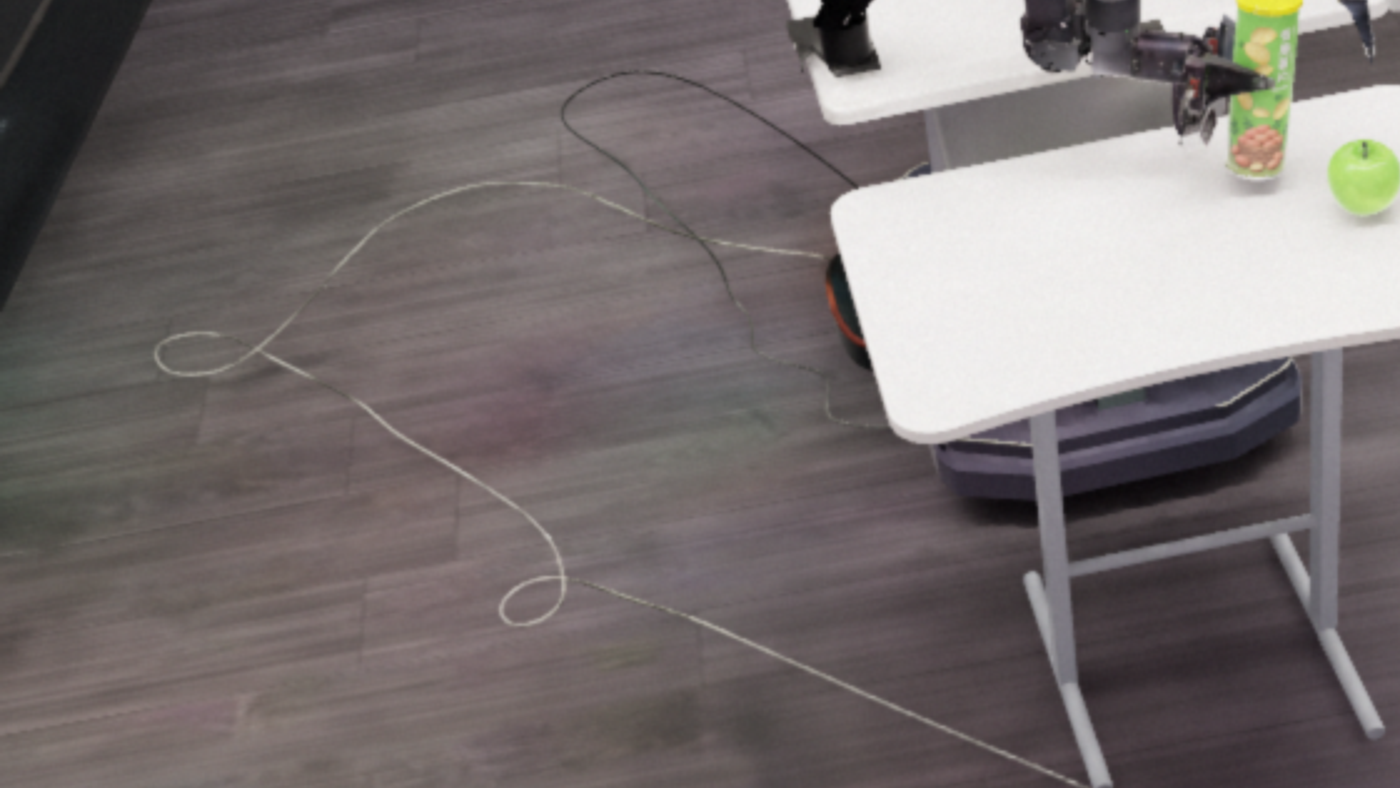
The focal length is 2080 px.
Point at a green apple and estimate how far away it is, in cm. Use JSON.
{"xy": [1356, 163], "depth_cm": 224.3}
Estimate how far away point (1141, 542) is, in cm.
286.4
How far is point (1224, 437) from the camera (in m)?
2.861
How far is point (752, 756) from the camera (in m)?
2.653
